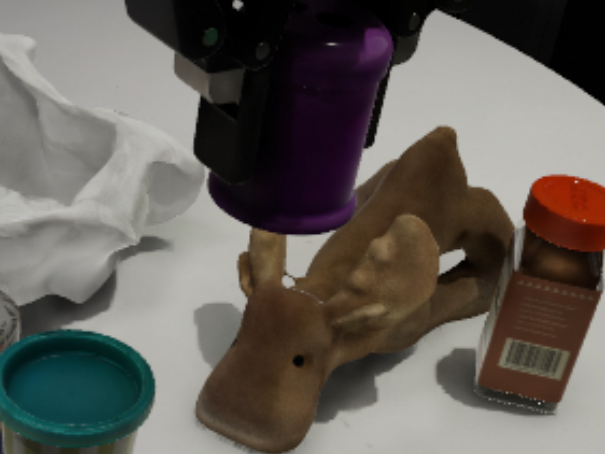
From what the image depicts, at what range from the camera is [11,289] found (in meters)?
0.532

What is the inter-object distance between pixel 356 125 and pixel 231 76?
0.041 metres

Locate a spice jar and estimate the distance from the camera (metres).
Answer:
(547, 280), 0.537 metres

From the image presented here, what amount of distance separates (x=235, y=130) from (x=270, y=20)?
1.39 inches

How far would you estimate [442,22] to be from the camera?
101.4 centimetres

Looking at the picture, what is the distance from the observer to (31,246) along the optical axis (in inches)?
20.54

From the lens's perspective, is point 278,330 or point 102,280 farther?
point 102,280

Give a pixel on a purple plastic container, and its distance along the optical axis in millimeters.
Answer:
[306, 173], 338 millimeters

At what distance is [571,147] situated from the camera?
843 millimetres

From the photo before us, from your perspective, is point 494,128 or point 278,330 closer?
point 278,330

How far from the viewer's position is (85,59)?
32.76 inches

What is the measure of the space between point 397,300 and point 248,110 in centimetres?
21.7

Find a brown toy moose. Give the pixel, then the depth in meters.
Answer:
(384, 276), 0.523 meters

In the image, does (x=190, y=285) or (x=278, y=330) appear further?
(x=190, y=285)

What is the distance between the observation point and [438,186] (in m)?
0.581

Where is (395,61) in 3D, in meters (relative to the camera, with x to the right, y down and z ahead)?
(0.028, -0.050, 0.360)

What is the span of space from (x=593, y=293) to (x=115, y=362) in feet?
0.810

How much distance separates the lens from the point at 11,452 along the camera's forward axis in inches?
14.22

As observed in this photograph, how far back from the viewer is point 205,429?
52.2 cm

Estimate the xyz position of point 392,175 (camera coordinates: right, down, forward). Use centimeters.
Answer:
(4.4, -2.5, 58.3)
